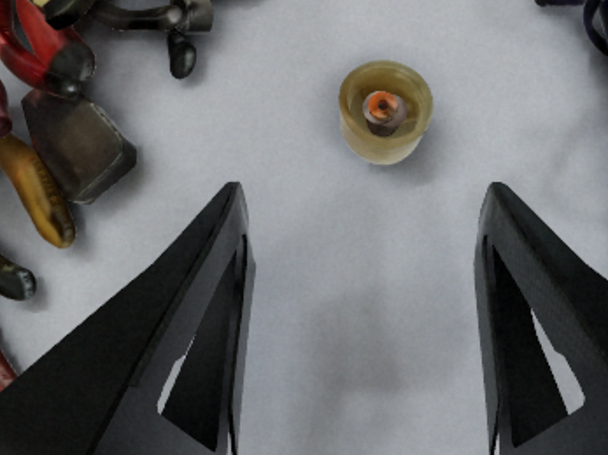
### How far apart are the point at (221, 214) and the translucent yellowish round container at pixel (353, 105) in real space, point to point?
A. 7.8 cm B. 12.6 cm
A

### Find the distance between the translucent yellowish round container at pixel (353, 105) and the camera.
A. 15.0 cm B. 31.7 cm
A

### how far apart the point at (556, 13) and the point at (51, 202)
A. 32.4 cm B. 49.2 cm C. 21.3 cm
C

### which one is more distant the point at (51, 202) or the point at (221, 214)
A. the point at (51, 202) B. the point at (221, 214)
A

